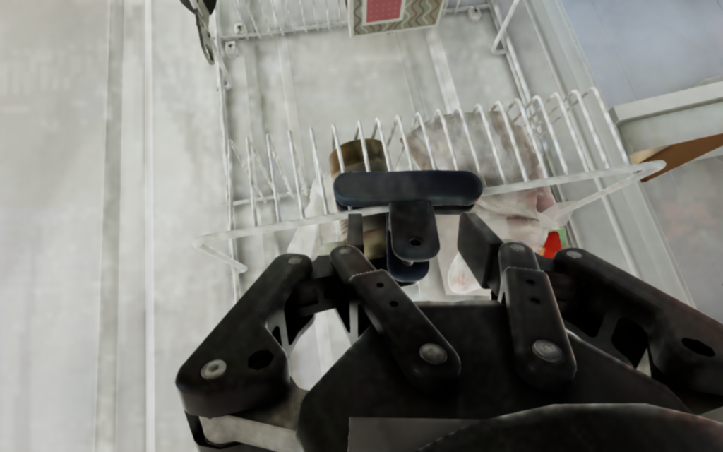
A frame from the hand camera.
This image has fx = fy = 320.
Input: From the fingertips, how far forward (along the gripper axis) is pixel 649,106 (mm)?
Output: Around 246 millimeters to go.
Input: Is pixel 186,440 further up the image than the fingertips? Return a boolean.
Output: False.
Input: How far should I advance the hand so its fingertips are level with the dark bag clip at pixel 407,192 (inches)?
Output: The dark bag clip at pixel 407,192 is 0.7 inches ahead.
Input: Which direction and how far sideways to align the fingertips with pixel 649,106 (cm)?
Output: 33.0 centimeters to the right to line up with pixel 649,106.
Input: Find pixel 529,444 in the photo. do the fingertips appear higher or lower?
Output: The fingertips are higher in the photo.
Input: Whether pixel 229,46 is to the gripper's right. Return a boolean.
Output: false
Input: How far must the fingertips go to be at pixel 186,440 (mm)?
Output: 252 millimeters, roughly.
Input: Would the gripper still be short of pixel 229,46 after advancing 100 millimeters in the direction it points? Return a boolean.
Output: true
